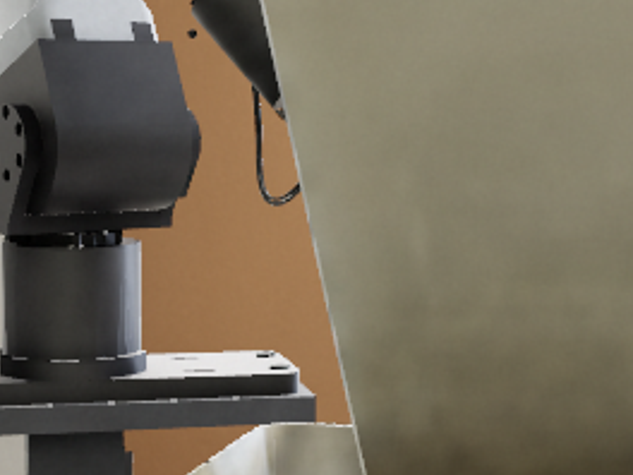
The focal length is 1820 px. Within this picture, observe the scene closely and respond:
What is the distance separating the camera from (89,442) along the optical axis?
2.701 feet

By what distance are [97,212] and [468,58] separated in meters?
0.429

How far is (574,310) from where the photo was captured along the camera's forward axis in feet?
1.438

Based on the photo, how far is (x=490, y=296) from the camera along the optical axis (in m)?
0.439

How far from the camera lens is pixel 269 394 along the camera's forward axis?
823 millimetres

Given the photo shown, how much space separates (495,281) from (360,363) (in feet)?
0.136

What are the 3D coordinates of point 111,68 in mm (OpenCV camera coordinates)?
(-88, -73, 796)

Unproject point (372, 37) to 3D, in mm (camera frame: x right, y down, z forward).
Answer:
(13, -45, 409)

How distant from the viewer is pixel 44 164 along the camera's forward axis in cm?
78.1

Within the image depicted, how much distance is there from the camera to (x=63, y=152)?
77.3cm

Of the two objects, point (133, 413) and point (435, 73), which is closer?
point (435, 73)

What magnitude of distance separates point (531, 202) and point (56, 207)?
1.311 feet

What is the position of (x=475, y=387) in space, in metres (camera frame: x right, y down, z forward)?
(0.040, 0.037, 0.453)

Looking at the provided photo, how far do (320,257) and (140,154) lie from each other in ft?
1.195

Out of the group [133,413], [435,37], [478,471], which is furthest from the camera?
[133,413]

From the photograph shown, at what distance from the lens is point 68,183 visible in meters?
0.780

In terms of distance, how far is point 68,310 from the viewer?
0.806m

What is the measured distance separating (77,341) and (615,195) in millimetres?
428

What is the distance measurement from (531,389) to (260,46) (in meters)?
0.250

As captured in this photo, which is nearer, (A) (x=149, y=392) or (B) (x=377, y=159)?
(B) (x=377, y=159)

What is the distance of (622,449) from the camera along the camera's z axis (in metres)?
0.457

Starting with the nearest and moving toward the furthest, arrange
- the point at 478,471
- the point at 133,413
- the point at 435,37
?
the point at 435,37 → the point at 478,471 → the point at 133,413
